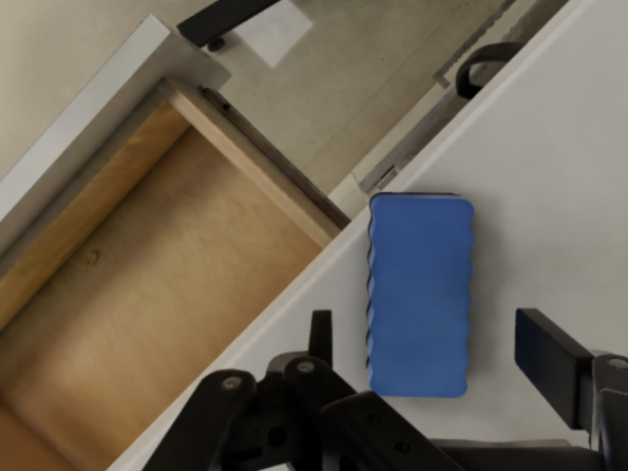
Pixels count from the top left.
| the blue eraser at (439, 305) span across | 53 mm. |
| the blue eraser at (439, 305) length | 108 mm. |
| depth to the blue eraser at (439, 305) | 210 mm. |
